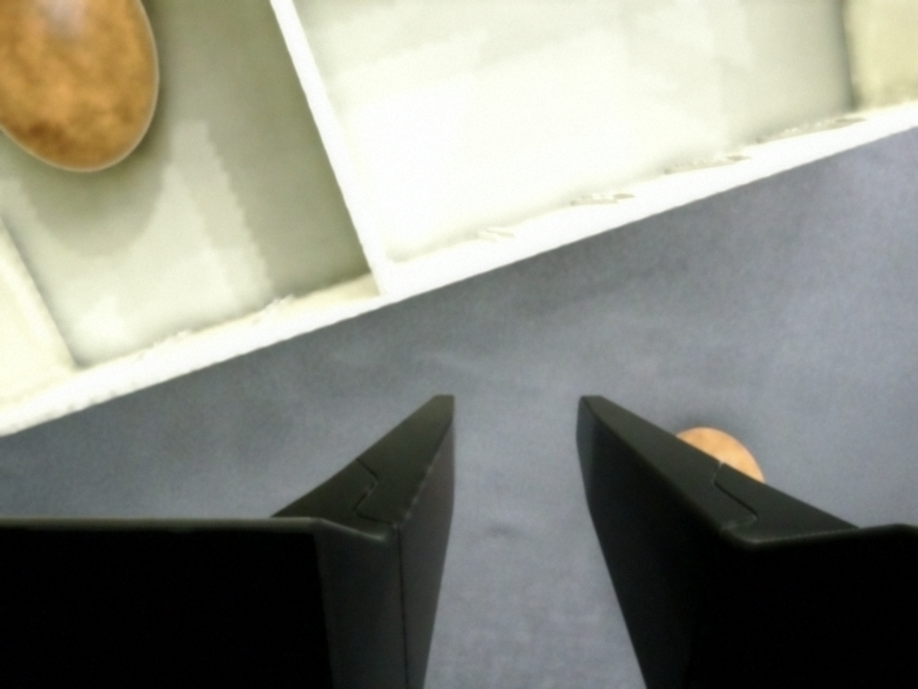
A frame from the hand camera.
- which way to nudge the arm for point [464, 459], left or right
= left
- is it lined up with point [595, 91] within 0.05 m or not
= Nope
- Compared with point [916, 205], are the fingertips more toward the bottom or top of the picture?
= Bottom
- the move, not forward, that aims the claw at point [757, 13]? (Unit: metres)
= right by 0.087, up by 0.089
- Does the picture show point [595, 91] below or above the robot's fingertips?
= Above
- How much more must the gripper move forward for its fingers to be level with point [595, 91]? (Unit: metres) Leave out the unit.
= 0.109
